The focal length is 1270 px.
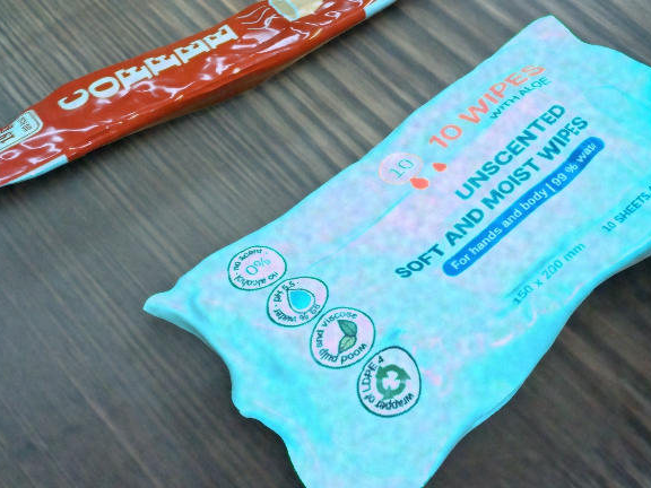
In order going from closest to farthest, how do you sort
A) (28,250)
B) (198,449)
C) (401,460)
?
(401,460) → (198,449) → (28,250)

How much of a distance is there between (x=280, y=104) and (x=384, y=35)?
0.036 meters

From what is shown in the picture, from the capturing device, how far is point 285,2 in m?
0.337

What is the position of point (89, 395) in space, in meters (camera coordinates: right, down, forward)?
(-0.054, 0.035, 0.291)

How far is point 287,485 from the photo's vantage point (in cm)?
27.1

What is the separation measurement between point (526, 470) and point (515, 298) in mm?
39

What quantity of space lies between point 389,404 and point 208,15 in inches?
6.19

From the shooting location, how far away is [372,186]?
28.4cm

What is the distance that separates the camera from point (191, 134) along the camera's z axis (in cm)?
33.3

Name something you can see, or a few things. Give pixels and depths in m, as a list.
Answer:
- wet wipes packet [425,286]: 0.259 m
- red coffee stick [223,62]: 0.323 m

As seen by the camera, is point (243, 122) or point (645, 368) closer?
point (645, 368)

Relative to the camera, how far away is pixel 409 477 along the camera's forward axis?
9.25 inches

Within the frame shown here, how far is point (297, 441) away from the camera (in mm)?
247

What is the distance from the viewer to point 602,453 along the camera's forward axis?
266 mm

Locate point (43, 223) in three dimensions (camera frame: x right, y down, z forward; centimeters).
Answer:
(-7.1, -0.5, 32.2)

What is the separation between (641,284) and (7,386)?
0.483ft

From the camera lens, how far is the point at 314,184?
0.318m

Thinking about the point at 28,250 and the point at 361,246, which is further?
the point at 28,250
